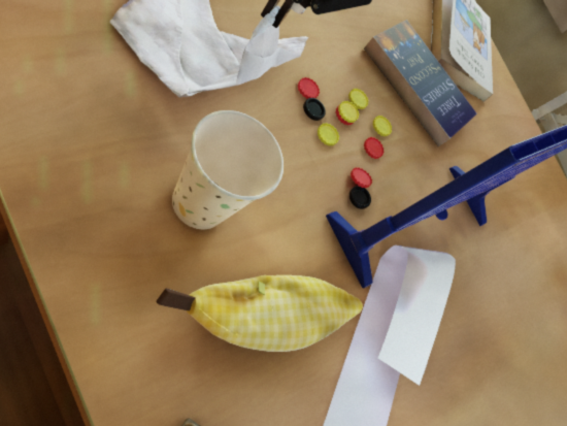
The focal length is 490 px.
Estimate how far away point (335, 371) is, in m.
0.542
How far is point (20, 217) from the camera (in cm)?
43.3
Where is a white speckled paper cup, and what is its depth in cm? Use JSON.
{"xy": [205, 196], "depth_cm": 44.1}
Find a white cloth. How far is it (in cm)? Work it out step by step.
Pixel: (193, 63)
Endpoints: (132, 48), (303, 48)
Span in pixels = 303 − 132 = 171 px
Actual span ≈ 20.4 cm
Depth = focal length × actual span / span in pixels = 490 × 20.4 / 171 = 58.5 cm
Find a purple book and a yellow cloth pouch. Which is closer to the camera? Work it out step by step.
Purple book: at (435, 107), depth ≈ 75.2 cm
Yellow cloth pouch: at (293, 303), depth ≈ 48.6 cm
Depths: 48.6 < 75.2
Closer: yellow cloth pouch
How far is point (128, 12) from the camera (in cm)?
55.3
